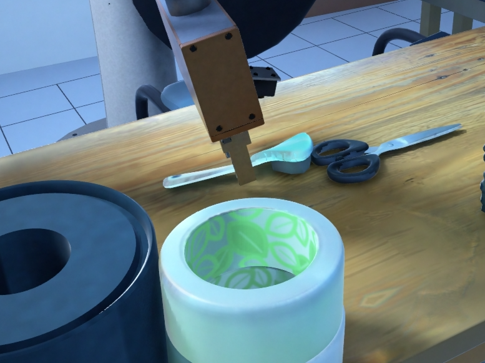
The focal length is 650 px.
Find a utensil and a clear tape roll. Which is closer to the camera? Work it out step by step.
Utensil: pixel (286, 158), depth ≈ 59.4 cm
Clear tape roll: pixel (306, 253), depth ≈ 39.6 cm
Comparison: 39.6 < 59.4
Answer: clear tape roll
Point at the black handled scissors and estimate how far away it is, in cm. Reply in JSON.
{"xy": [342, 156], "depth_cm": 61.3}
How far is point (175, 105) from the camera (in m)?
0.974
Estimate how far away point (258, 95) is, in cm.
56.2
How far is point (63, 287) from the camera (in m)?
0.352
